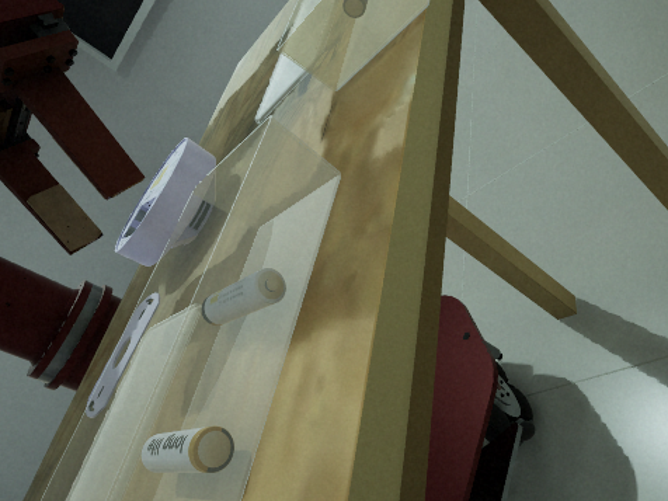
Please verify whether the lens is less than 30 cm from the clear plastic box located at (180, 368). Yes.
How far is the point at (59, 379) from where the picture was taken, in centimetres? 64.4 cm.
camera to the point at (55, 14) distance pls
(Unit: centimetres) 25.8 cm.
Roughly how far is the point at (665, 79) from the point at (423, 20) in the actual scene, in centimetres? 103.9 cm.
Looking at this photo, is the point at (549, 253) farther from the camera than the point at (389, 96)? Yes.
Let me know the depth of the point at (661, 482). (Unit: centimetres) 68.3 cm.
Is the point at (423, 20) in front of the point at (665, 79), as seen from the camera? Yes.
